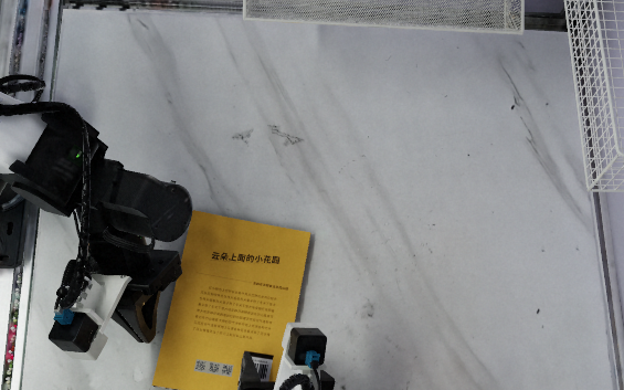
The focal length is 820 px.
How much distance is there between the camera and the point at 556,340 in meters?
1.004

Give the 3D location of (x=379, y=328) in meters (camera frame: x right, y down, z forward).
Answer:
(0.083, 0.163, 0.999)

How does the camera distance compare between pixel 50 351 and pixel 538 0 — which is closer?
pixel 50 351

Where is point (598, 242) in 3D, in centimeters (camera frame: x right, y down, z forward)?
(37.7, 6.3, 104.7)

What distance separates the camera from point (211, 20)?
1118mm

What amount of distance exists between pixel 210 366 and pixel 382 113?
0.391 metres

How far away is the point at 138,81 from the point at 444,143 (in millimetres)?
404

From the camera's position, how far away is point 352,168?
1063 mm

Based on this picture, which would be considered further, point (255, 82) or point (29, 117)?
point (255, 82)

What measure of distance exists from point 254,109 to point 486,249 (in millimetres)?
350

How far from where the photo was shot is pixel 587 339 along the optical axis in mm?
1006

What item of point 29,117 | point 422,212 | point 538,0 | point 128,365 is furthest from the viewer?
point 538,0

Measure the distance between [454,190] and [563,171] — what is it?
0.156 meters

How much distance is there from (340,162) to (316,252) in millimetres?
123

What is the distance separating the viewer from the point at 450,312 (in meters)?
1.009

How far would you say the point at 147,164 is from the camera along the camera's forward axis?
105.1 cm

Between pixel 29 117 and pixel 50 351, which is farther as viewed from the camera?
pixel 50 351

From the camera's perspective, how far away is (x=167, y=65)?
109.4 centimetres

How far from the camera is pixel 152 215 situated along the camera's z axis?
0.793m

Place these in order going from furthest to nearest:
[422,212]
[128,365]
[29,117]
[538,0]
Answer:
1. [538,0]
2. [422,212]
3. [128,365]
4. [29,117]

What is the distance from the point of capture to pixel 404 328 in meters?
1.001

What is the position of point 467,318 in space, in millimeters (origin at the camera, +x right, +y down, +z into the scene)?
(194, 154, 1008)

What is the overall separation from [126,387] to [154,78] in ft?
1.272
